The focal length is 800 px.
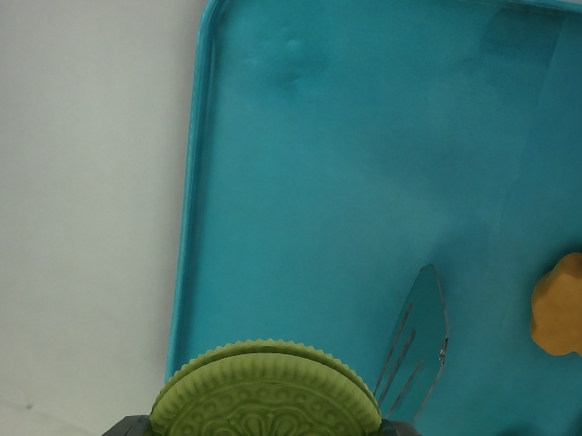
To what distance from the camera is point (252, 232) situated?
25.0 centimetres

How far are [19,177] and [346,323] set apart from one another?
11.5cm

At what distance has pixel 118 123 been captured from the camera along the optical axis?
238 mm

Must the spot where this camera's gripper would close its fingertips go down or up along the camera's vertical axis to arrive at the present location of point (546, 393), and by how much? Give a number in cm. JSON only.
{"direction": "down", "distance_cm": 2.6}

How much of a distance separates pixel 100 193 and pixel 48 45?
4.8 cm

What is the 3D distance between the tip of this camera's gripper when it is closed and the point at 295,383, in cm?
1.2

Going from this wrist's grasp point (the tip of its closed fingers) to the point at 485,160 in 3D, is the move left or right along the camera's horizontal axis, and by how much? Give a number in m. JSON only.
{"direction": "right", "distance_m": 0.063}

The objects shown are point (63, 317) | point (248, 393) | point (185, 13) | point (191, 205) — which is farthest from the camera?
point (63, 317)

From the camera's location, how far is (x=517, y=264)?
10.05 inches

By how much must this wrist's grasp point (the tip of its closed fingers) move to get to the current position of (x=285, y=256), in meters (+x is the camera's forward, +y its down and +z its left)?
(0.109, -0.023, -0.003)

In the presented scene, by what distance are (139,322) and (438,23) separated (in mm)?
138

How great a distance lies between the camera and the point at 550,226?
0.817ft

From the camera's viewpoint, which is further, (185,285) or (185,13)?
(185,285)

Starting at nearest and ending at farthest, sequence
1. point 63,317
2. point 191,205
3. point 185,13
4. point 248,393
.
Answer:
point 248,393
point 185,13
point 191,205
point 63,317

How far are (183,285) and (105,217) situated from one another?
33mm

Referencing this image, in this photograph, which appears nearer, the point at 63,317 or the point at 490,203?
the point at 490,203

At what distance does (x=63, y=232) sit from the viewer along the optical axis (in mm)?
255

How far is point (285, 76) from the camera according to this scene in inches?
8.94

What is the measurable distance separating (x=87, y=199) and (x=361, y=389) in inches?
5.35

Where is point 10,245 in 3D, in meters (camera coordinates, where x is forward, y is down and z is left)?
(0.257, 0.009, 0.091)

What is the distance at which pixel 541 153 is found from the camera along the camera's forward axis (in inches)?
9.36

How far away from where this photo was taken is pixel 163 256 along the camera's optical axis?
10.19 inches

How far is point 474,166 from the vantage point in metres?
0.240

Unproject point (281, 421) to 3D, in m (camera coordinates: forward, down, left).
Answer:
(0.141, 0.036, 0.002)

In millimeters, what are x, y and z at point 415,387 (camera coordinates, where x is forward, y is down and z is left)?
(223, 47, -35)

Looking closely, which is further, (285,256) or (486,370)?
(486,370)

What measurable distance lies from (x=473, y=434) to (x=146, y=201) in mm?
144
